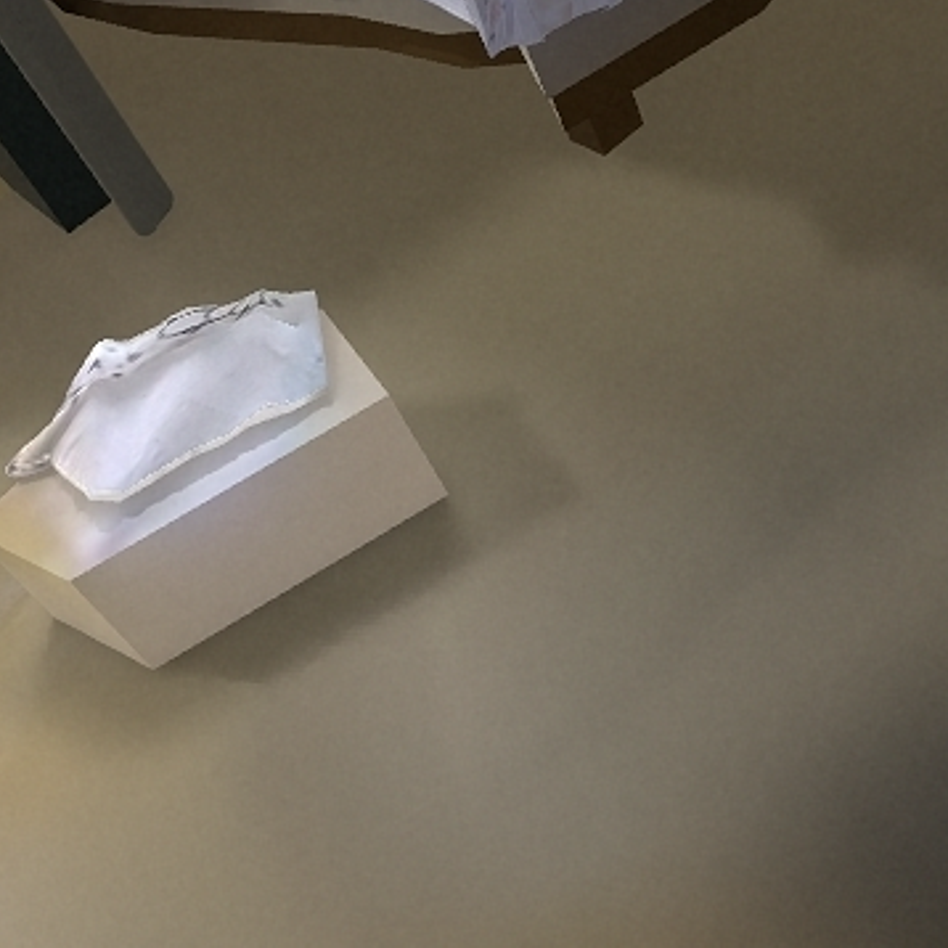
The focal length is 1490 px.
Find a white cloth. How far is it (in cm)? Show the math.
Location: (104, 417)
Opposite edges: (8, 474), (317, 313)
Size in the image = √((317 − 8)² + (474 − 313)²) = 348 px
Real size ≈ 25.0 cm
Depth = focal length × real size ÷ size in the image = 1490 × 25.0 ÷ 348 = 107.0 cm
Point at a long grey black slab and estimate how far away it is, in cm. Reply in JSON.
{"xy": [80, 115], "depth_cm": 136.1}
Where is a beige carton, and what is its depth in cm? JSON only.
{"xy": [168, 546], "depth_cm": 100.8}
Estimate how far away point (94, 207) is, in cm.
151.1
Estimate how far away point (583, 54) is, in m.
1.007
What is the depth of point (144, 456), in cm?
101.7
